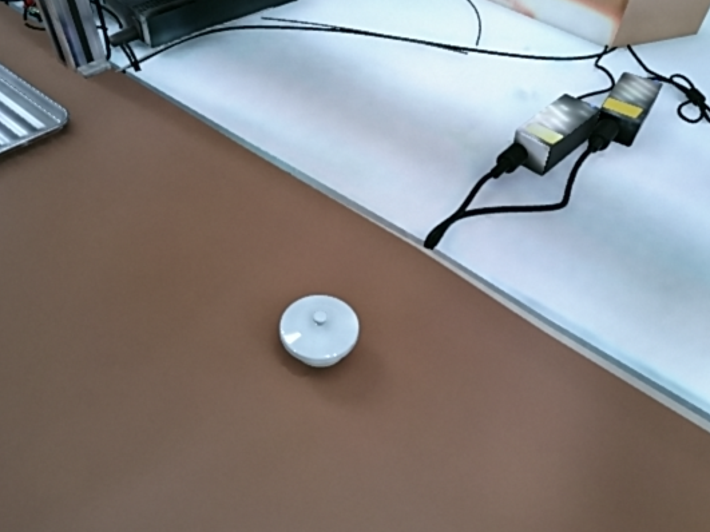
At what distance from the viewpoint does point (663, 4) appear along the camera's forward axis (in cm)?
70.2

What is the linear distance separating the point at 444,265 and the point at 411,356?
93 mm

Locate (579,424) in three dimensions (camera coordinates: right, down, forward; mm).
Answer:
(141, 100, 358)

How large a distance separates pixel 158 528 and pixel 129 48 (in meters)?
0.538

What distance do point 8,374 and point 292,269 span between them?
200 millimetres

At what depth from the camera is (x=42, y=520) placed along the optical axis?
0.305 m

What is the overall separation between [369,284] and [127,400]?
18.5 cm

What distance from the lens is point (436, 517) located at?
0.315 m

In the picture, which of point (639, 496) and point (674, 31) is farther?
point (674, 31)

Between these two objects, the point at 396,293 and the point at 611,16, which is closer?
the point at 396,293

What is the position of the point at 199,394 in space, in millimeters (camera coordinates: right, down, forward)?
(-98, 82, 360)

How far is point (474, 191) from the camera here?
0.497 meters

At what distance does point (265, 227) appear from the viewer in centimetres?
46.7

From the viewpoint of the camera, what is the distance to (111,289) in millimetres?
415

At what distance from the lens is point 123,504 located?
31.2cm

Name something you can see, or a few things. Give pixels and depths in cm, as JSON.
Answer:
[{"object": "power brick", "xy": [554, 142], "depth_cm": 51.2}]

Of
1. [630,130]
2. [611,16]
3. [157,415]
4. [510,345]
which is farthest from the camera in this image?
[611,16]

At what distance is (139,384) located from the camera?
0.363 meters
